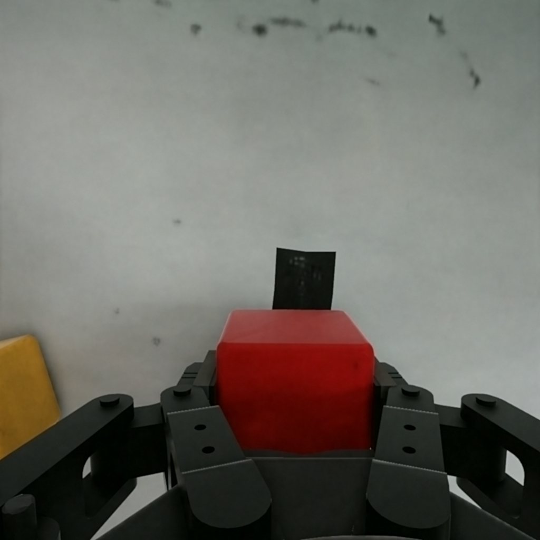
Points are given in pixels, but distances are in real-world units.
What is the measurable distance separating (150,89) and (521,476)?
0.890ft

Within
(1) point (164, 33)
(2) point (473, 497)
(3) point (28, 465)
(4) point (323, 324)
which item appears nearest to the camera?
(3) point (28, 465)

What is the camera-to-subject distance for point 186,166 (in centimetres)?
20.0

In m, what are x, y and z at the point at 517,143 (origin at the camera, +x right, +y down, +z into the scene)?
(0.116, -0.060, 0.196)

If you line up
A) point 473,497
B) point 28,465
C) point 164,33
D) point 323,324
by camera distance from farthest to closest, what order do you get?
point 164,33, point 323,324, point 473,497, point 28,465

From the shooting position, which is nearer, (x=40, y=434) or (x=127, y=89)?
(x=40, y=434)

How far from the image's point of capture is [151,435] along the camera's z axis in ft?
0.36

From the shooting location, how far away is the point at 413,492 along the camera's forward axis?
0.208 ft

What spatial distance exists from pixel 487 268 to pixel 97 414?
0.604 ft

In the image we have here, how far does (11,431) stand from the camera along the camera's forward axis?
180 millimetres

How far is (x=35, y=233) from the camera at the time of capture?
0.676ft

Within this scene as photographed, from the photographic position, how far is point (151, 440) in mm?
110

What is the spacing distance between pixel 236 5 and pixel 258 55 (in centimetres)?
2.4

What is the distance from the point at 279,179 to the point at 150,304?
9.0 cm

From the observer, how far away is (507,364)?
210 mm

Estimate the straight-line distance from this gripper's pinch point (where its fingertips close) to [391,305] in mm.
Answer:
76

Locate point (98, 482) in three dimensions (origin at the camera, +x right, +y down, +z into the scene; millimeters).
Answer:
(-45, 55, 108)

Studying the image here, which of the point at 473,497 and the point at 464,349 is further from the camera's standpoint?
the point at 464,349

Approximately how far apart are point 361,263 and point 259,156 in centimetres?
7.2

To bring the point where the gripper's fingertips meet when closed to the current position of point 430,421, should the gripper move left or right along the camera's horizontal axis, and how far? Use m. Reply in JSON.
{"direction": "right", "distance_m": 0.028}

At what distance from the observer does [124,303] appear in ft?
0.69

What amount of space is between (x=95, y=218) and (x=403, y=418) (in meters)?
0.17

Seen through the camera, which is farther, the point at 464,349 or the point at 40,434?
the point at 464,349

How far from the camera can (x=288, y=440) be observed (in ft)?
0.42

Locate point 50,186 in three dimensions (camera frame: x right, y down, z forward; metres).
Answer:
(-0.107, -0.041, 0.203)

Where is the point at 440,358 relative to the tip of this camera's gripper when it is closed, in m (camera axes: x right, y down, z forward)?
(0.079, 0.004, 0.053)

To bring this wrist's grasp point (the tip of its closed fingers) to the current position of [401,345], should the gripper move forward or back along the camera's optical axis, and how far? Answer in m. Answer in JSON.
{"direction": "forward", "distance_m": 0.052}
